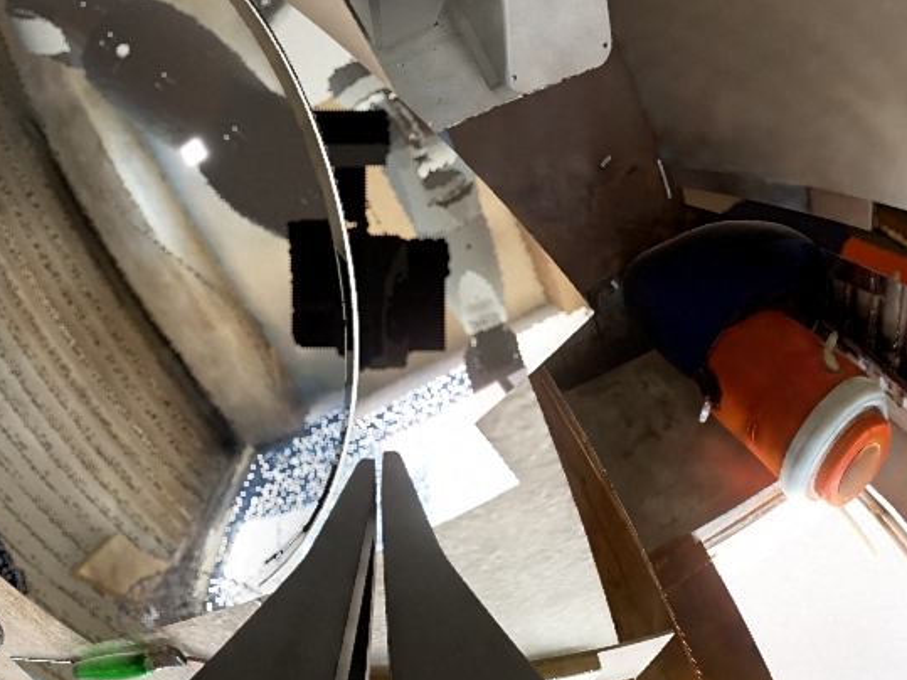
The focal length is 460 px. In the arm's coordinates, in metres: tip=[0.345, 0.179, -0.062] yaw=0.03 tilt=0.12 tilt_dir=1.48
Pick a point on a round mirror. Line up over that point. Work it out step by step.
Round mirror: at (138, 357)
Where the gripper would land: (381, 387)
Gap right in the picture ≈ -0.072 m
Gap up in the picture ≈ 0.009 m
Picture right, in the arm's axes = (cos(yaw), sin(yaw)) = (cos(0.03), sin(0.03)) = (1.000, 0.030)
Picture up, in the arm's axes = (-sin(yaw), cos(yaw)) = (-0.030, 1.000)
Move = gap right × picture right + gap up × picture up = -0.072 × (1.000, 0.030) + 0.009 × (-0.030, 1.000) = (-0.072, 0.007) m
Target = tip + move = (0.345, 0.179) + (-0.072, 0.007) = (0.273, 0.186) m
Length of the move = √((-0.072)² + 0.007²) = 0.072 m
Lined up before moving (within 0.02 m)? 0.072 ≥ 0.02, so no
